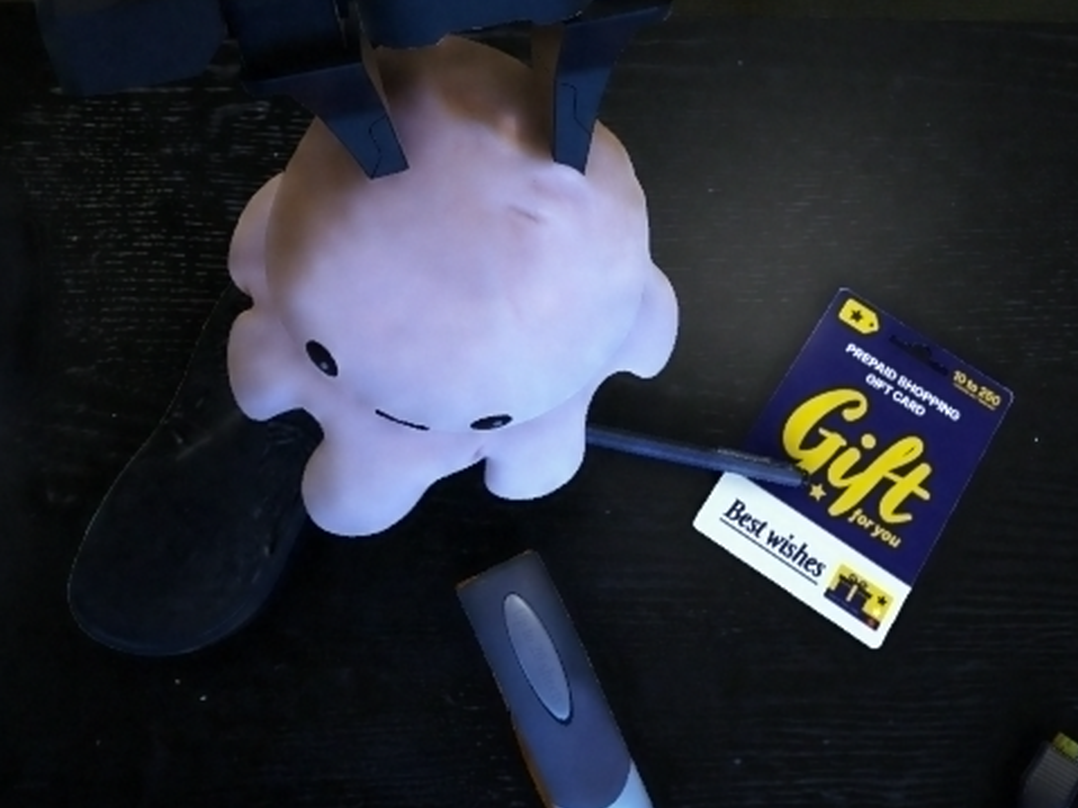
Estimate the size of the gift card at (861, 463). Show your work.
Physical size ≈ 13.3 cm
Edges: (783, 588), (936, 344)
Size in the image = √((936 − 783)² + (588 − 344)²) = 288 px
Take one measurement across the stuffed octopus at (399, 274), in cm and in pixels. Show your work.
Physical size ≈ 12.7 cm
Edges: (279, 175), (585, 427)
Size in the image = √((585 − 279)² + (427 − 175)²) = 396 px
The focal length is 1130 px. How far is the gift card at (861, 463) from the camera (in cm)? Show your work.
Distance from the camera = focal length × physical size / size in the image = 1130 × 13.3 / 288 = 52.2 cm
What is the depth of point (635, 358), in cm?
38.4
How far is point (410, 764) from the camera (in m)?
0.45
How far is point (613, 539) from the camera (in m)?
0.48
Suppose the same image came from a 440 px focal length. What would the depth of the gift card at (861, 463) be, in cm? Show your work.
Distance from the camera = focal length × physical size / size in the image = 440 × 13.3 / 288 = 20.3 cm
